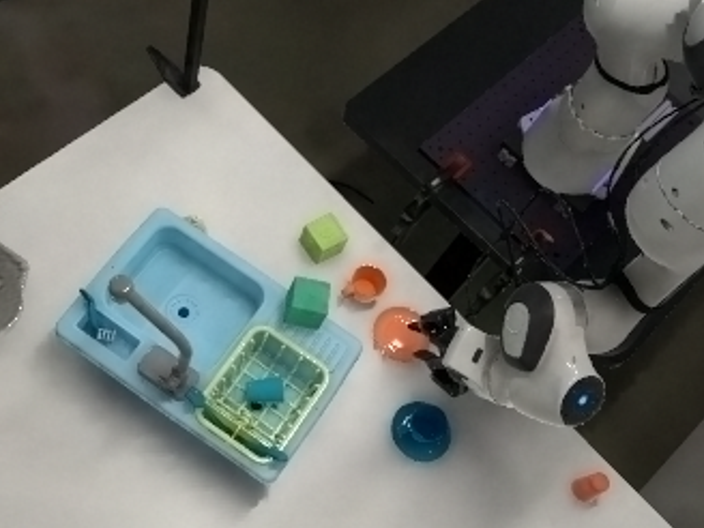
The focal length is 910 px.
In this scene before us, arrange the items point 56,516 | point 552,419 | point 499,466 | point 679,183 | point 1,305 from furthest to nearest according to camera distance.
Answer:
point 499,466, point 1,305, point 56,516, point 552,419, point 679,183

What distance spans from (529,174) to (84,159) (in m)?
0.740

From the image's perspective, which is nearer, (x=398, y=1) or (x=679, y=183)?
(x=679, y=183)

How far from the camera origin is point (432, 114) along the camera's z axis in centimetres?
158.1

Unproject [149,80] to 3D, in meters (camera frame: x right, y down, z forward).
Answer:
(-0.538, -0.485, 2.389)

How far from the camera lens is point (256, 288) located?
1.383 m

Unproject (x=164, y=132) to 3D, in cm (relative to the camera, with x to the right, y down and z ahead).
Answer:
(-32.6, -22.9, 156.2)

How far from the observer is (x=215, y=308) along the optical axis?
140.0cm

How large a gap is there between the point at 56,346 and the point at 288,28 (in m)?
1.487

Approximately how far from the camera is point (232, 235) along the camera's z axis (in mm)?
1508

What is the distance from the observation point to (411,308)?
1.534 m

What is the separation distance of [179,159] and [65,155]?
192 mm

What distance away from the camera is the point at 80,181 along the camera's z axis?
4.851 feet

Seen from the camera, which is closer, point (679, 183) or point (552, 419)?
point (679, 183)

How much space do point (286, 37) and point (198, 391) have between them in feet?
5.058

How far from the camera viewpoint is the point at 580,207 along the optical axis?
1516 millimetres

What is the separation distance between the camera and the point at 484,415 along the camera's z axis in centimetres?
148.1
